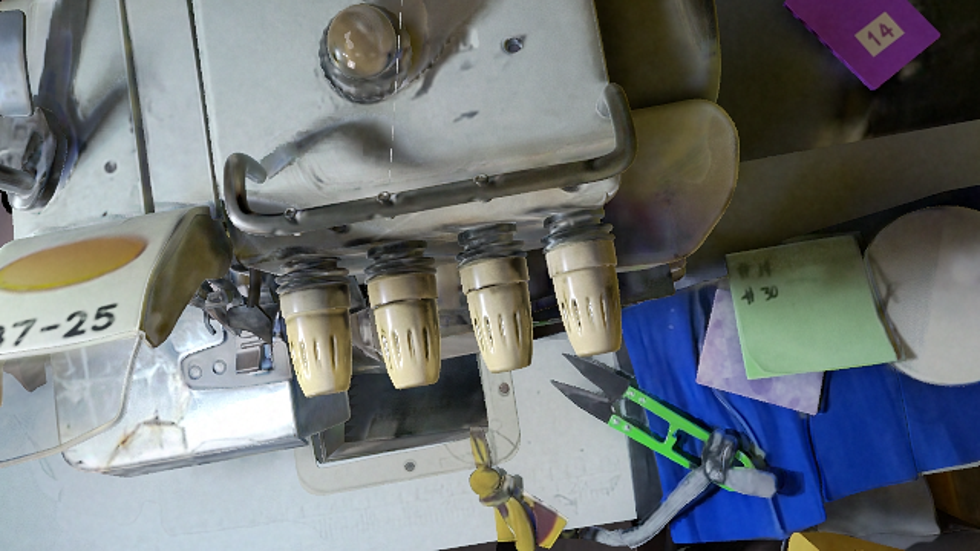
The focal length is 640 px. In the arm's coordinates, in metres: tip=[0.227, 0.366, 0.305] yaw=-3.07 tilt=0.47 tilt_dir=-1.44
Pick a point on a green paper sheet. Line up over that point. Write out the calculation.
Green paper sheet: at (800, 282)
Spot straight below the gripper: (522, 390)
Offset right in the picture ≈ 0.156 m
Offset up in the picture ≈ 0.053 m
Picture right, in the arm's axes = (cos(yaw), sin(yaw)) = (cos(-3.07), sin(-3.07)) = (-0.997, -0.072)
Picture up, in the arm's axes = (-sin(yaw), cos(yaw)) = (0.072, -0.997)
Move = offset right * picture right + offset up * picture up = 0.156 * (-0.997, -0.072) + 0.053 * (0.072, -0.997) = (-0.152, -0.064) m
Goal = tip + move = (0.227, 0.366) + (-0.152, -0.064) = (0.075, 0.302) m
Distance to move = sqrt((-0.152)^2 + (-0.064)^2) = 0.165 m
Already lined up (within 0.02 m)? 0.165 >= 0.02, so no
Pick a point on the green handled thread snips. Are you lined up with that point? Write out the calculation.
Green handled thread snips: at (607, 415)
Spot straight below the gripper: (522, 390)
Offset right in the picture ≈ 0.048 m
Offset up in the picture ≈ -0.015 m
Picture right, in the arm's axes = (cos(yaw), sin(yaw)) = (cos(-3.07), sin(-3.07)) = (-0.997, -0.072)
Picture up, in the arm's axes = (-sin(yaw), cos(yaw)) = (0.072, -0.997)
Move = offset right * picture right + offset up * picture up = 0.048 * (-0.997, -0.072) + (-0.015) * (0.072, -0.997) = (-0.049, 0.011) m
Goal = tip + move = (0.227, 0.366) + (-0.049, 0.011) = (0.178, 0.377) m
Distance to move = sqrt((-0.049)^2 + 0.011^2) = 0.050 m
Lined up (within 0.02 m)? 0.050 >= 0.02, so no
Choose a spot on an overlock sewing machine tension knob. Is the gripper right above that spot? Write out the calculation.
Overlock sewing machine tension knob: at (317, 348)
Spot straight below the gripper: (522, 390)
Offset right in the picture ≈ -0.059 m
Offset up in the picture ≈ 0.032 m
Picture right, in the arm's axes = (cos(yaw), sin(yaw)) = (cos(-3.07), sin(-3.07)) = (-0.997, -0.072)
Picture up, in the arm's axes = (-sin(yaw), cos(yaw)) = (0.072, -0.997)
Move = offset right * picture right + offset up * picture up = -0.059 * (-0.997, -0.072) + 0.032 * (0.072, -0.997) = (0.061, -0.028) m
Goal = tip + move = (0.227, 0.366) + (0.061, -0.028) = (0.288, 0.338) m
Distance to move = sqrt(0.061^2 + (-0.028)^2) = 0.067 m
Lined up (within 0.02 m)? 0.067 >= 0.02, so no
